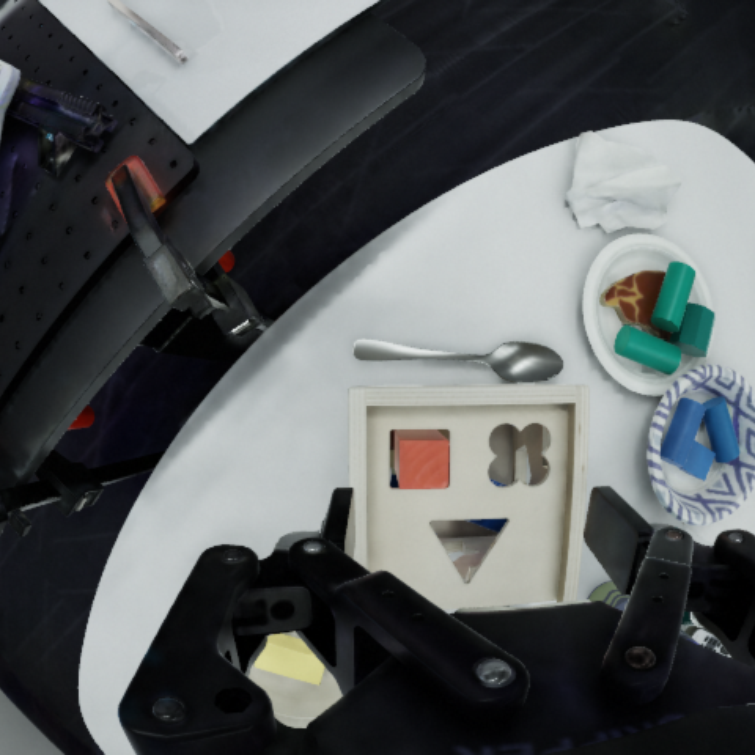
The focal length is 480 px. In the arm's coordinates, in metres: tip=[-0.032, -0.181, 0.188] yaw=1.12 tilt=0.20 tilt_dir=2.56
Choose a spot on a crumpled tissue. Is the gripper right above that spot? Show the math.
Crumpled tissue: pixel (620, 191)
Spot straight below the gripper: (434, 456)
Offset right in the image ~ 0.185 m
Offset up in the image ~ 0.217 m
Image right, in the arm's axes = (cos(yaw), sin(yaw)) = (cos(1.12), sin(1.12)) = (0.436, 0.900)
Image up, in the arm's axes = (-sin(yaw), cos(yaw)) = (-0.900, 0.436)
Move = offset right * image right + offset up * image up = 0.185 * (0.436, 0.900) + 0.217 * (-0.900, 0.436) = (-0.115, 0.261) m
New position = tip + move = (-0.032, -0.181) + (-0.115, 0.261) = (-0.147, 0.080) m
Length of the move = sqrt((-0.115)**2 + 0.261**2) = 0.285 m
Lined up (within 0.02 m)? 0.285 >= 0.02, so no
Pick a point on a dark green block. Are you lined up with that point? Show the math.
Dark green block: pixel (694, 335)
Spot straight below the gripper: (434, 456)
Offset right in the image ~ 0.250 m
Offset up in the image ~ 0.087 m
Image right, in the arm's axes = (cos(yaw), sin(yaw)) = (cos(1.12), sin(1.12)) = (0.436, 0.900)
Image up, in the arm's axes = (-sin(yaw), cos(yaw)) = (-0.900, 0.436)
Move = offset right * image right + offset up * image up = 0.250 * (0.436, 0.900) + 0.087 * (-0.900, 0.436) = (0.031, 0.263) m
New position = tip + move = (-0.032, -0.181) + (0.031, 0.263) = (-0.001, 0.082) m
Length of the move = sqrt(0.031**2 + 0.263**2) = 0.265 m
Lined up (within 0.02 m)? 0.265 >= 0.02, so no
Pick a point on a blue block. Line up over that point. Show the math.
Blue block: pixel (696, 463)
Spot straight below the gripper: (434, 456)
Offset right in the image ~ 0.271 m
Offset up in the image ~ -0.032 m
Image right, in the arm's axes = (cos(yaw), sin(yaw)) = (cos(1.12), sin(1.12)) = (0.436, 0.900)
Image up, in the arm's axes = (-sin(yaw), cos(yaw)) = (-0.900, 0.436)
Move = offset right * image right + offset up * image up = 0.271 * (0.436, 0.900) + (-0.032) * (-0.900, 0.436) = (0.147, 0.230) m
New position = tip + move = (-0.032, -0.181) + (0.147, 0.230) = (0.115, 0.049) m
Length of the move = sqrt(0.147**2 + 0.230**2) = 0.273 m
Lined up to begin with (within 0.02 m)? 0.273 >= 0.02, so no
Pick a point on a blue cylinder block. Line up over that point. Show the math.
Blue cylinder block: pixel (688, 417)
Spot straight below the gripper: (434, 456)
Offset right in the image ~ 0.252 m
Offset up in the image ~ 0.013 m
Image right, in the arm's axes = (cos(yaw), sin(yaw)) = (cos(1.12), sin(1.12)) = (0.436, 0.900)
Image up, in the arm's axes = (-sin(yaw), cos(yaw)) = (-0.900, 0.436)
Move = offset right * image right + offset up * image up = 0.252 * (0.436, 0.900) + 0.013 * (-0.900, 0.436) = (0.098, 0.232) m
New position = tip + move = (-0.032, -0.181) + (0.098, 0.232) = (0.066, 0.051) m
Length of the move = sqrt(0.098**2 + 0.232**2) = 0.252 m
Lined up to begin with (within 0.02 m)? 0.252 >= 0.02, so no
